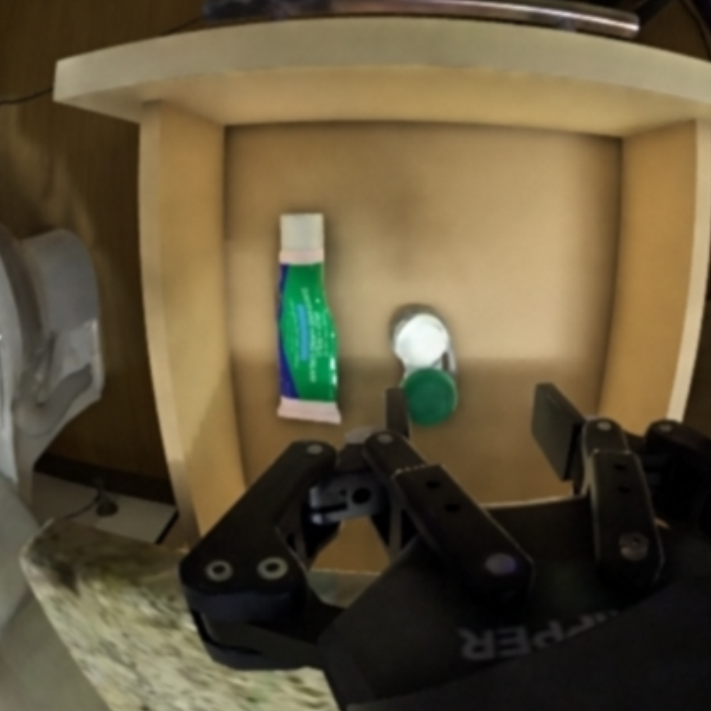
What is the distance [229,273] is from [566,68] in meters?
0.203

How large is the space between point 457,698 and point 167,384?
187 millimetres

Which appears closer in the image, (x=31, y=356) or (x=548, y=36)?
(x=548, y=36)

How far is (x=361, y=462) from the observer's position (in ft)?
0.396

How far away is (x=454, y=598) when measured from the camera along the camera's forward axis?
0.227 feet

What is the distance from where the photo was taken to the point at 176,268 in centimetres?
19.4

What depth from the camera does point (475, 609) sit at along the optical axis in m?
0.066

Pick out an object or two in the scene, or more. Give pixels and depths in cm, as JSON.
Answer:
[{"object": "green tube", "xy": [302, 334], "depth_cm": 24.9}]

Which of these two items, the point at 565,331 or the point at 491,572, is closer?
the point at 491,572

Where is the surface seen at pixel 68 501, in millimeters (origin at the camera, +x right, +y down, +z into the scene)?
(-756, 409, 1015)

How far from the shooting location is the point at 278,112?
0.198 meters

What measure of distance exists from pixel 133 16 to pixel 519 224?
1099 mm

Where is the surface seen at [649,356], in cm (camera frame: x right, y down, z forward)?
(14.8, 0.5, 19.9)

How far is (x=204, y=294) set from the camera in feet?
0.750

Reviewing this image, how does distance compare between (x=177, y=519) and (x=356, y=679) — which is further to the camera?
(x=177, y=519)

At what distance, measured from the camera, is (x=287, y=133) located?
0.742 feet

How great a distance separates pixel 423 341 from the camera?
245 mm

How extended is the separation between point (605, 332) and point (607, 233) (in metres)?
0.060
